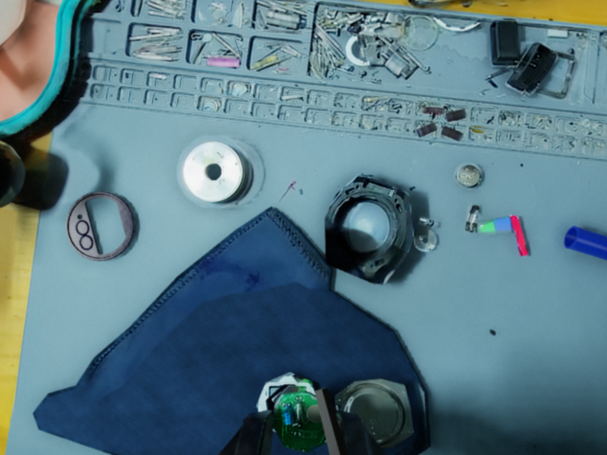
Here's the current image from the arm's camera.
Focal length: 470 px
Input: Estimate the camera's range to the dark navy cloth seen at x=254, y=323. (in centimetres) Just the number.
Output: 22.7
Input: Tell me the distance between the camera and the spot at pixel x=544, y=164. (in centimetres) Just the number.
Output: 22.5
Input: How far into the scene is the spot at pixel x=234, y=356, counting from the camera (centimetres)? Just the number.
Output: 22.7
Input: If I'm looking through this camera, how far away is the silver round metal block seen at x=220, y=154 (centimetres)? Just the number.
Output: 22.2
Input: Does the spot at pixel x=261, y=106 lie beyond 48 centimetres of the camera?
Output: No
Input: Camera distance of the spot at pixel x=511, y=310 (centimetres)? Just the number.
Output: 22.6
Input: What's the depth to the small watch fittings seen at x=357, y=26 (centimetres)? Just the number.
Output: 22.2
Input: Estimate the camera's range to the spot at pixel x=445, y=328. (in centimetres) Just the number.
Output: 22.8
